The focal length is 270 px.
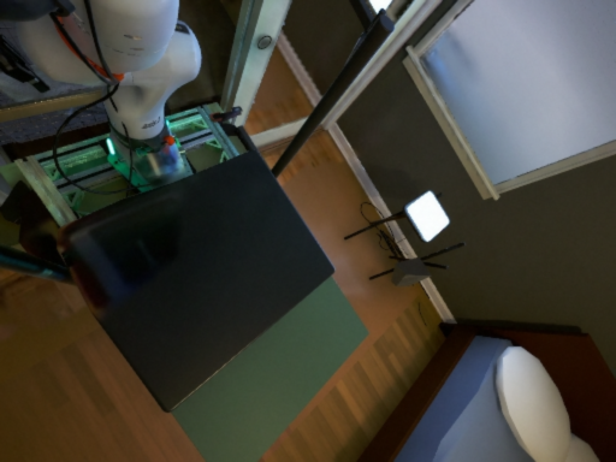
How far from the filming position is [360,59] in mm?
454

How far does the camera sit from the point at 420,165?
1815mm

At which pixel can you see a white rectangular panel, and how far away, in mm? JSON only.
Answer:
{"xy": [427, 218], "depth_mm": 1498}

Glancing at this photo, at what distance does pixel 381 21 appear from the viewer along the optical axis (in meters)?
0.403

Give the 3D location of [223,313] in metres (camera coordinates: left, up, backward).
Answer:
(0.200, -0.195, -0.627)

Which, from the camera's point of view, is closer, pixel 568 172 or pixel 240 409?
pixel 240 409

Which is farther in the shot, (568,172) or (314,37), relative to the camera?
(568,172)

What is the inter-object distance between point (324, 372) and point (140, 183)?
792 millimetres

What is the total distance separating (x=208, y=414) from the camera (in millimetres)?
707

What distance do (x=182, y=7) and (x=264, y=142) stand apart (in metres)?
0.793

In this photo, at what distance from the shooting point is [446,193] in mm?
1766

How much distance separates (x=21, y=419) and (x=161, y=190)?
1.338 m

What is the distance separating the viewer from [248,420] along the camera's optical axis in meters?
0.744

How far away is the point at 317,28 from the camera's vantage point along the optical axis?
1038mm

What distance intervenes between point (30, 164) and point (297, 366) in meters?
0.890

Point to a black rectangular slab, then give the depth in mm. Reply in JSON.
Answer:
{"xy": [220, 246], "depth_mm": 662}

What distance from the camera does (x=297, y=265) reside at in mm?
741

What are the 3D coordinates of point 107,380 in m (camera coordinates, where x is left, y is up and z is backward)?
(0.959, -0.717, -1.272)
